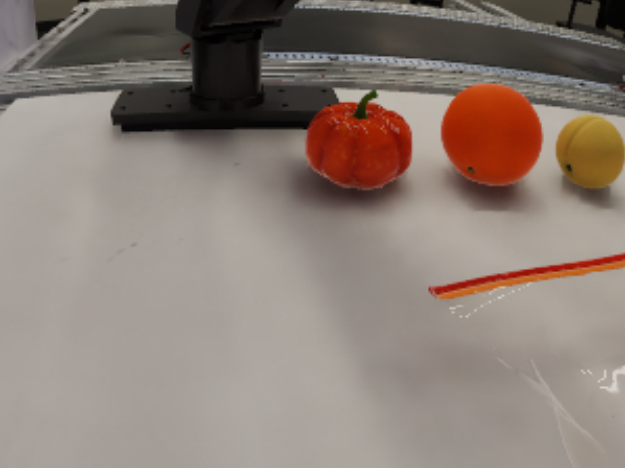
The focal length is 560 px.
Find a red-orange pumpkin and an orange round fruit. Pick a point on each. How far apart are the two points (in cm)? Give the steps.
Red-orange pumpkin: at (379, 153), depth: about 35.5 cm
Orange round fruit: at (471, 136), depth: about 36.7 cm
Difference across the image: about 6.9 cm
Depth difference = 36.7 - 35.5 = 1.2 cm
Distance = sqrt(difference across the image^2 + depth difference^2) = sqrt(6.9^2 + 1.2^2) = 7.0 cm
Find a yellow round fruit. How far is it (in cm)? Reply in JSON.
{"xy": [590, 151], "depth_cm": 38.7}
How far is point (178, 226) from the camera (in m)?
0.337
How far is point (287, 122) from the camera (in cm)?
46.3
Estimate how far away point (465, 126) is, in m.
0.369
